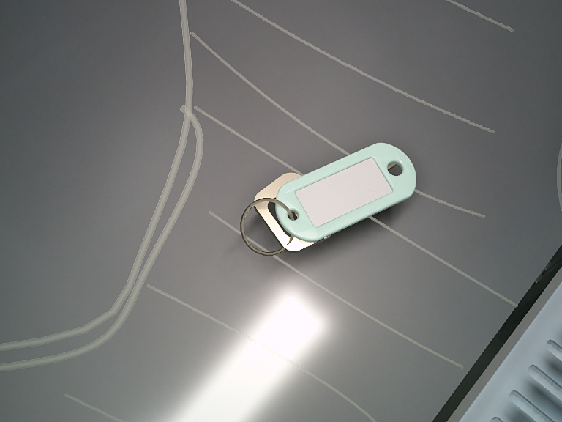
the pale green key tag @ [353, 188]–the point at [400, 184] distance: 16mm
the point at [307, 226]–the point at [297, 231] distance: 4mm
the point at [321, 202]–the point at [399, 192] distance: 26mm
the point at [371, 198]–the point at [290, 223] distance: 29mm
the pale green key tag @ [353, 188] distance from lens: 318mm
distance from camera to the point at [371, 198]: 318mm
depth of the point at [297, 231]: 309mm
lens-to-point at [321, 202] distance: 315mm
